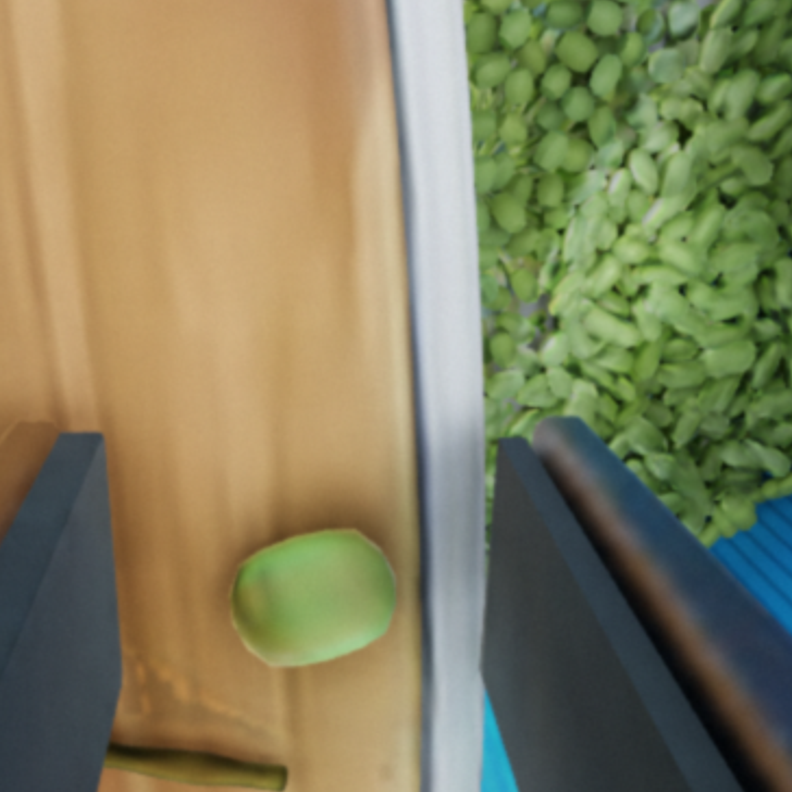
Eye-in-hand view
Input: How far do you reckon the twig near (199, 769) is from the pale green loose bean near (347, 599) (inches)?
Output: 0.9 in.
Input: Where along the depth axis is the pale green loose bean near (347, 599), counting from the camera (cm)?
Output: 8.1 cm.
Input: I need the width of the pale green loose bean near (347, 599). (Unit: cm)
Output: 1.3 cm.
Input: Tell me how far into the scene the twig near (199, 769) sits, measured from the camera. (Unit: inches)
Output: 3.6 in.
